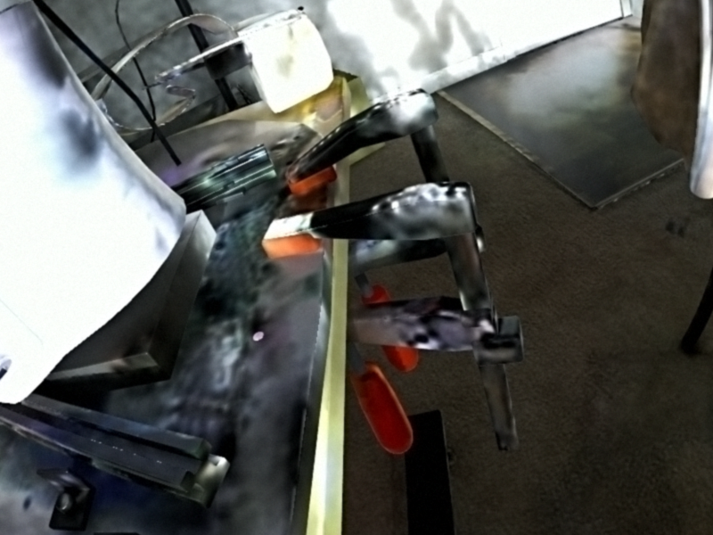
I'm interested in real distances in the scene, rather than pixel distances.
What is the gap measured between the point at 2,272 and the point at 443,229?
202 millimetres

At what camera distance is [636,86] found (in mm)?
435

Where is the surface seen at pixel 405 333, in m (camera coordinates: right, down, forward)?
(0.029, 0.039, 0.310)

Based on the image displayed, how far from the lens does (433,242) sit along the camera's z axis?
1.257ft

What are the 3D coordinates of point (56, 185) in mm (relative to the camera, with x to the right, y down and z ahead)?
(-129, -36, 200)

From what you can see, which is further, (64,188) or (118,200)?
(118,200)

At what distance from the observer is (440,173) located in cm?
35.8

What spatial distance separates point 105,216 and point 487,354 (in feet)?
0.734

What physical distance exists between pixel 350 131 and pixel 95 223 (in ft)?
0.540

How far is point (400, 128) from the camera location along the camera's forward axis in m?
0.323

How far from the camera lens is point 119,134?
0.465 meters

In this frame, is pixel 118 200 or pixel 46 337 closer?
pixel 46 337

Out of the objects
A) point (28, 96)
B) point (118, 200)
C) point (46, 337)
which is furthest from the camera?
point (118, 200)

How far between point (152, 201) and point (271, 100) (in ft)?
0.897

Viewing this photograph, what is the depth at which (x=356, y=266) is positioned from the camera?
0.378 metres

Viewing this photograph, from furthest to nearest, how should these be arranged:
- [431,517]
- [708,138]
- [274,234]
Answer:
[431,517], [708,138], [274,234]

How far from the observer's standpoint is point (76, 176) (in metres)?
0.207

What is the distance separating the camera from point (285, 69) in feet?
1.539

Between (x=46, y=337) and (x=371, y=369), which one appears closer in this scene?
(x=46, y=337)

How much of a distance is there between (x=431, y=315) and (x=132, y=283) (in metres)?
0.163

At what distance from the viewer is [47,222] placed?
19.9cm

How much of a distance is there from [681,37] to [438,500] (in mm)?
745

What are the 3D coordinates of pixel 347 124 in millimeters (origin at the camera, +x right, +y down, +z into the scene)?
(-6, -90, 322)
